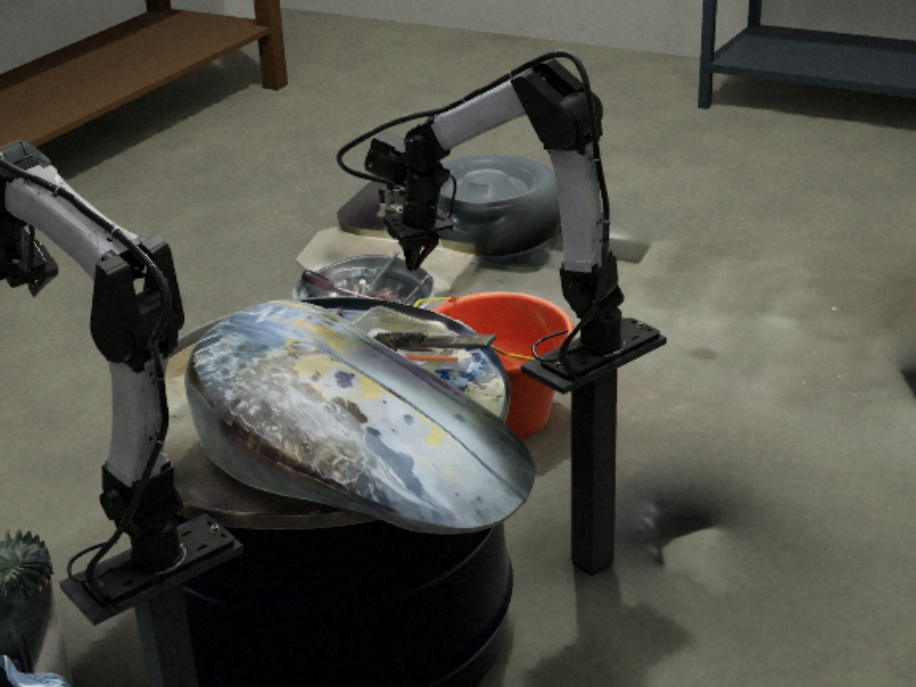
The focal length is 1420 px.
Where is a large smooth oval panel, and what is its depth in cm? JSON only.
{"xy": [298, 425], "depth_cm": 189.5}
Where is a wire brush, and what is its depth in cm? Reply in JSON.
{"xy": [450, 341], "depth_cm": 219.2}
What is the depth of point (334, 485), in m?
1.855
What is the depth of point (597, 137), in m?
2.039
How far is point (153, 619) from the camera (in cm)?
184.9
